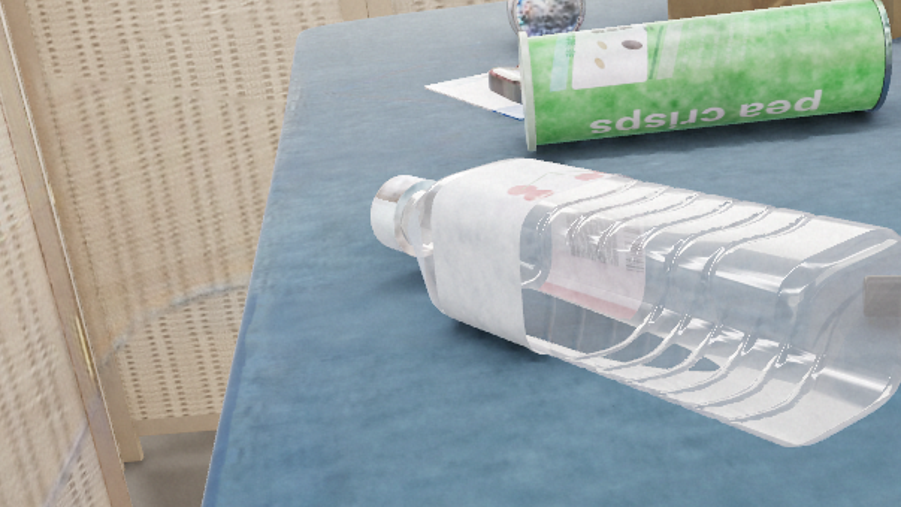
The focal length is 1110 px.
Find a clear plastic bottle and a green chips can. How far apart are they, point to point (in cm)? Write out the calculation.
Clear plastic bottle: at (703, 293), depth ≈ 32.2 cm
Green chips can: at (791, 60), depth ≈ 62.0 cm
Difference in the image plane ≈ 19.2 cm
Depth difference = 62.0 - 32.2 = 29.8 cm
Distance = √(difference in the image plane² + depth difference²) = √(19.2² + 29.8²) = 35.4 cm
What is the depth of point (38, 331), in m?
1.258
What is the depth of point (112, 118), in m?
1.749
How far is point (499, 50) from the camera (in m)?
1.018
